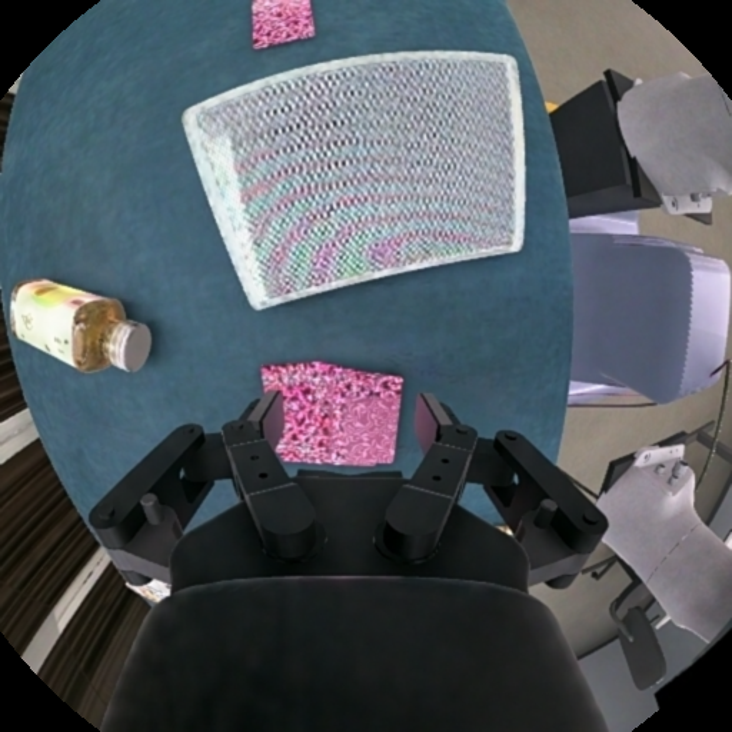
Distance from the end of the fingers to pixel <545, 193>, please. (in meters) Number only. 0.254
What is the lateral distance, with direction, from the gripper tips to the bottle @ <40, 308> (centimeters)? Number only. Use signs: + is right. -28.2
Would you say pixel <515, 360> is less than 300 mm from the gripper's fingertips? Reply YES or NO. YES.
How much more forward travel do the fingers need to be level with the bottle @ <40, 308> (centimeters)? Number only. 4.6
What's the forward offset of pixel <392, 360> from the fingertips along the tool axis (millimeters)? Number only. 106
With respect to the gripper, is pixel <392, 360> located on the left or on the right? right
